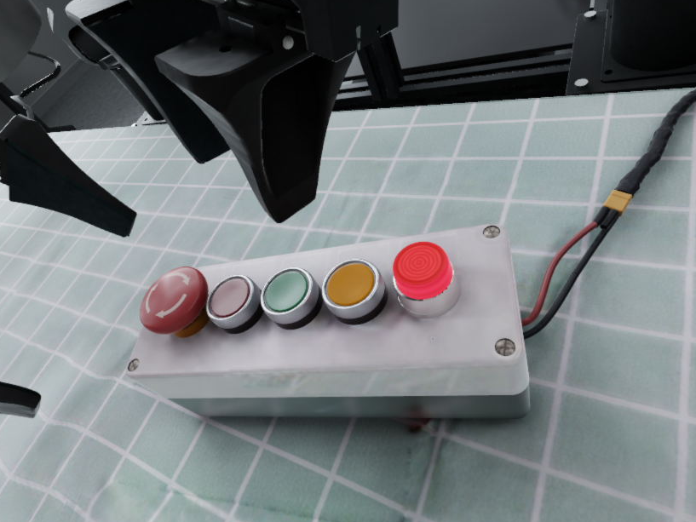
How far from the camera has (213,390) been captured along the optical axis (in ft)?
0.721

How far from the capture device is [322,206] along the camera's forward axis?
1.116ft

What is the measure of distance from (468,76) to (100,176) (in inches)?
17.10

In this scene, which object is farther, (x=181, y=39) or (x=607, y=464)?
(x=607, y=464)

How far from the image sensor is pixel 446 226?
0.288 m

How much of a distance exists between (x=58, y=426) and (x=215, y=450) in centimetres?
13.8

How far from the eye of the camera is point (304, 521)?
0.694 feet

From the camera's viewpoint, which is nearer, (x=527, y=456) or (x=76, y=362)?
(x=527, y=456)

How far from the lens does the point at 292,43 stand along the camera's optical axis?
0.346ft

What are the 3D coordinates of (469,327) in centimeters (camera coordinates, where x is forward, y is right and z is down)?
(17.4, 4.6, 2.5)

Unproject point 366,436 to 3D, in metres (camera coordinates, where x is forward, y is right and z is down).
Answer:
(0.226, 0.009, 0.089)

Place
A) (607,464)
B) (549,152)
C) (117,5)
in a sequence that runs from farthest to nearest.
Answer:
(549,152) → (607,464) → (117,5)

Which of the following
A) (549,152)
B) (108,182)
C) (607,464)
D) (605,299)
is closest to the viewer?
(607,464)

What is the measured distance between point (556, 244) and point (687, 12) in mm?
183

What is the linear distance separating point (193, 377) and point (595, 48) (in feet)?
1.284

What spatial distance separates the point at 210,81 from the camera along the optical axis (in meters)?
0.100

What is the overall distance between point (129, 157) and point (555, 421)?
1.655ft

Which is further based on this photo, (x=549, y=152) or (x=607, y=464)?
(x=549, y=152)

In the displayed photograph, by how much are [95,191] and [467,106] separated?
26.9 centimetres

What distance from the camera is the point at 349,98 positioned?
542 millimetres

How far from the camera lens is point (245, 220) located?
36.2 cm

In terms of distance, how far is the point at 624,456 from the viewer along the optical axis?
7.38 inches

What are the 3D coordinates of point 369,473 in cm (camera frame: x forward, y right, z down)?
(21.5, 1.0, 10.2)
